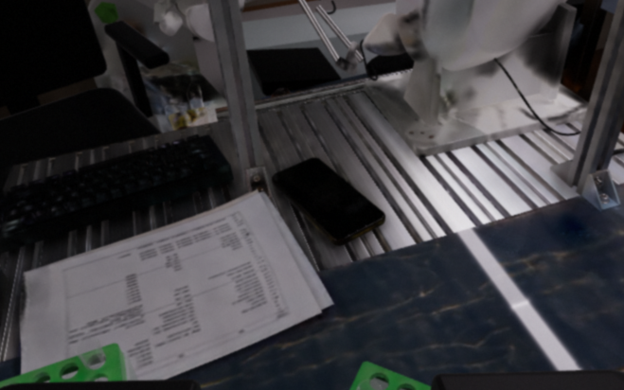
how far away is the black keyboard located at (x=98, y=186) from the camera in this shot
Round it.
Around 69 centimeters.

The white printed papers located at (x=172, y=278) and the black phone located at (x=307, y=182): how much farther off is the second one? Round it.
Close to 11 centimeters.

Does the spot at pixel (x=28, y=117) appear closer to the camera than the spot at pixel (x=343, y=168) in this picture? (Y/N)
N

